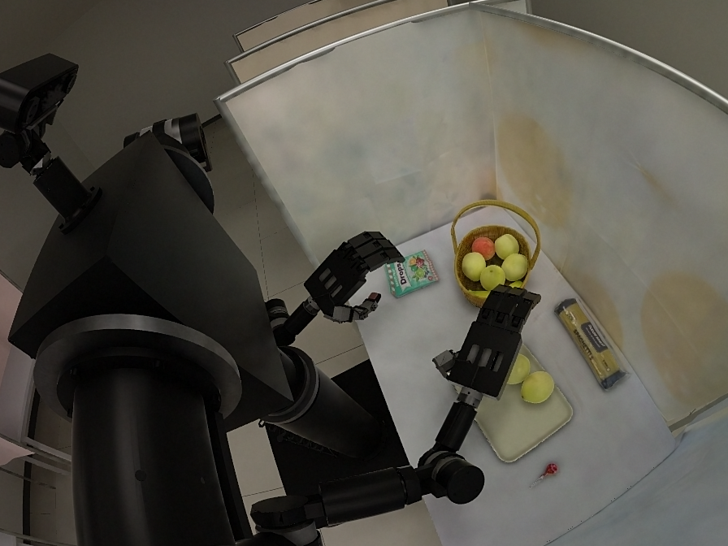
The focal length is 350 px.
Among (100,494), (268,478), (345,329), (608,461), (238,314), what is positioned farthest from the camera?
(345,329)

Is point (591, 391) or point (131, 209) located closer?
point (131, 209)

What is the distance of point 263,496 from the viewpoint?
4.680ft

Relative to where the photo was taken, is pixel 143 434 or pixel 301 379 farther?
pixel 301 379

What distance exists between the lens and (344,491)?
18.05 inches

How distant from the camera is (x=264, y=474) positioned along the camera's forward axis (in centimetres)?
150.0

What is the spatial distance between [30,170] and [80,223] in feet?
0.289

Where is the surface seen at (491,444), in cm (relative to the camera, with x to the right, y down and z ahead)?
(29.7, 40.2, 70.1)

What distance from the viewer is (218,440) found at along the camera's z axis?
0.961 ft

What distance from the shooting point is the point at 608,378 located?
0.676m

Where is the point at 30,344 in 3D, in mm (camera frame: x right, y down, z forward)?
(-323, 74, 218)

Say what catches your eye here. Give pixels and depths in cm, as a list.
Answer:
- spaghetti pack (595, 353): 72.6 cm
- green candy bag (411, 279): 104.3 cm

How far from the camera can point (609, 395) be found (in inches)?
26.57

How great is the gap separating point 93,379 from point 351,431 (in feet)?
2.492

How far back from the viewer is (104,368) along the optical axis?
217mm

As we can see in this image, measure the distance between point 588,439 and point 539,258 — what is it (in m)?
0.553

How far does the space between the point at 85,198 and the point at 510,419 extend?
90.6 centimetres

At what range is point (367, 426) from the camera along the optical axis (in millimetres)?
973
